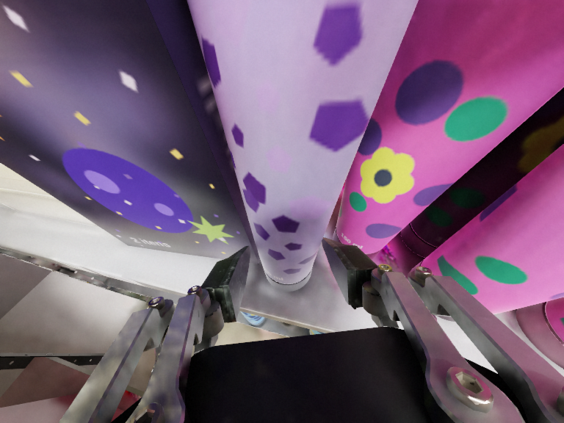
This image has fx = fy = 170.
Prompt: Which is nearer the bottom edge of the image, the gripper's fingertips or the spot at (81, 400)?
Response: The spot at (81, 400).

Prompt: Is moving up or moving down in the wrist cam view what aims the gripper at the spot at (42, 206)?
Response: up

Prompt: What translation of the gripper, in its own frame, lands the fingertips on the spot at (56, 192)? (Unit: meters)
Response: 0.182 left / 0.042 up / 0.012 forward

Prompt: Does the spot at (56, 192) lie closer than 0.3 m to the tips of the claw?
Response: Yes.

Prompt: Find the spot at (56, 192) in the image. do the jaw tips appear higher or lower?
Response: Lower.

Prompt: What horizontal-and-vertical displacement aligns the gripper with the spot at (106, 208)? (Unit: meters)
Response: 0.150 left / 0.028 up

